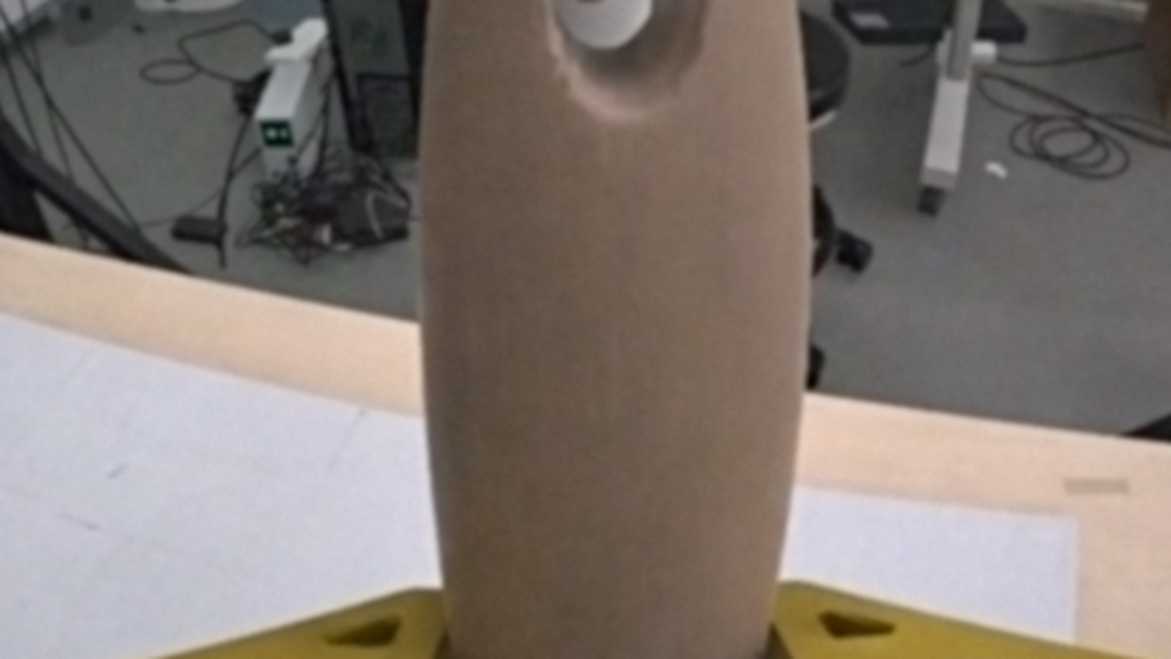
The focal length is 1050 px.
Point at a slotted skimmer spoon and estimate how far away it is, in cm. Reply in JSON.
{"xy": [572, 569], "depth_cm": 6.3}
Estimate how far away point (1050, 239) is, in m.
1.637
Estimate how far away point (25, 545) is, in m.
0.525
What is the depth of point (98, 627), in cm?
48.2
